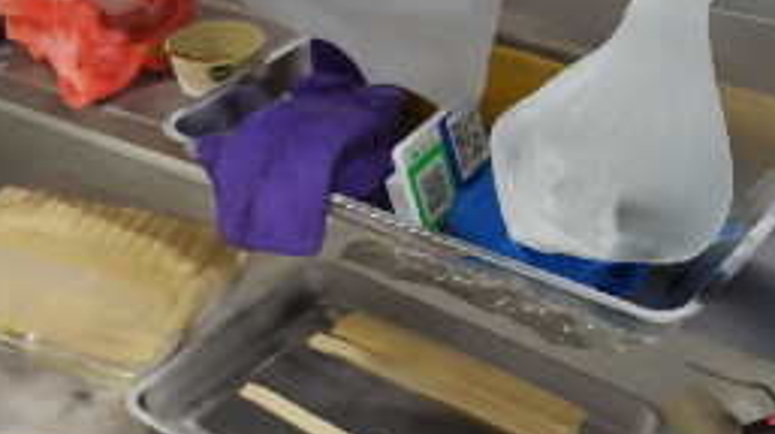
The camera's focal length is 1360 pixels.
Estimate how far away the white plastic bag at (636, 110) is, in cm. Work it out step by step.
Actual size: about 16.6 cm
Edges: (513, 106), (723, 114)
Apparent size = sqrt((723 - 513)^2 + (114 - 106)^2) = 210 px
Distance = focal length * actual size / apparent size = 1360 * 16.6 / 210 = 107.5 cm
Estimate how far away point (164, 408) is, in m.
1.536
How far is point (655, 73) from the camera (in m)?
1.050
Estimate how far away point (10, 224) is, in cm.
178.6
